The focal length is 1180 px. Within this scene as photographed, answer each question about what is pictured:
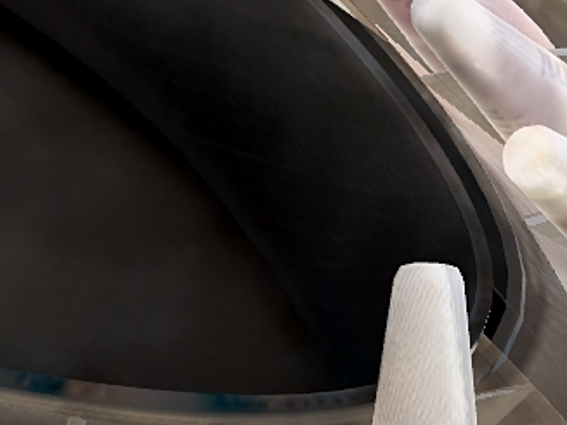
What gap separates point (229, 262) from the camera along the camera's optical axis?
0.740ft

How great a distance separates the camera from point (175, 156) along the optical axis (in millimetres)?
242

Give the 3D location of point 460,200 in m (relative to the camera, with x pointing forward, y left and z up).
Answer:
(0.184, -0.028, 0.002)

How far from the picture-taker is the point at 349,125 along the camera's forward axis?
0.207m

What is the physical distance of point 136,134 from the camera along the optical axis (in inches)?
9.68

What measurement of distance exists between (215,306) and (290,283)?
1.4 centimetres

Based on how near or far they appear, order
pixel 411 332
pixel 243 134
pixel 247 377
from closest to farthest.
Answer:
pixel 411 332 → pixel 247 377 → pixel 243 134

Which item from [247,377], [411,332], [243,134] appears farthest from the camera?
[243,134]

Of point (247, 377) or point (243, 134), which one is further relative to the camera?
point (243, 134)

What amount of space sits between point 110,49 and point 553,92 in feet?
0.337

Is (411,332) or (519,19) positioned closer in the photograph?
(411,332)

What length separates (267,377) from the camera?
209mm

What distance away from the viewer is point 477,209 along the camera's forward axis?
2.148 ft

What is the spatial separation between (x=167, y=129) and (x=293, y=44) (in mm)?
41

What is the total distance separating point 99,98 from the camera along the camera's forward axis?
252 mm

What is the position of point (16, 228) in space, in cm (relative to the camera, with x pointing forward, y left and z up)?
(22.8, 4.9, -0.3)

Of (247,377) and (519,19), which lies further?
(519,19)

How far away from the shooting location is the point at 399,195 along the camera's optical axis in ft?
0.644

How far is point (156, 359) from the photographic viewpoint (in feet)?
0.690

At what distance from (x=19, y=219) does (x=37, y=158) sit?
1.6 cm

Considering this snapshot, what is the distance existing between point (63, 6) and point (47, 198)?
50 millimetres

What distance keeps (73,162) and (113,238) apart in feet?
0.070

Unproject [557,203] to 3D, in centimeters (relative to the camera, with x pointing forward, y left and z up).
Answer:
(16.2, -3.8, 0.1)
